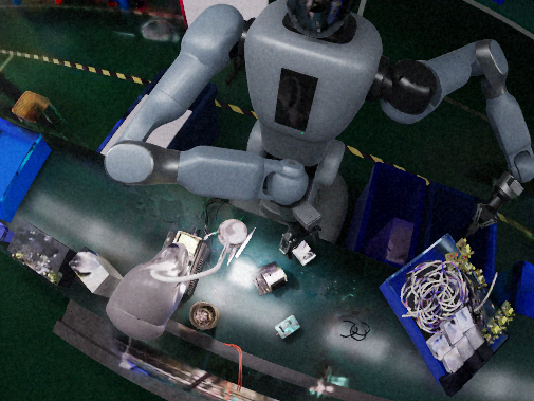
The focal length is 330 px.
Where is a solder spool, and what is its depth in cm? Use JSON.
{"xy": [273, 276], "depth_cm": 90.6}
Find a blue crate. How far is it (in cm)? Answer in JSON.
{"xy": [3, 171], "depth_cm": 108.1}
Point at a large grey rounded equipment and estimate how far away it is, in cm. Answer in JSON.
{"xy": [151, 284], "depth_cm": 68.5}
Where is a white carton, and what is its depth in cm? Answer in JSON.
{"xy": [99, 276], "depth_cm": 80.6}
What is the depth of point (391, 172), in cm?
148.5
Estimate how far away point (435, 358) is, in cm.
77.5
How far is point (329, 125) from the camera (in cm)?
65.3
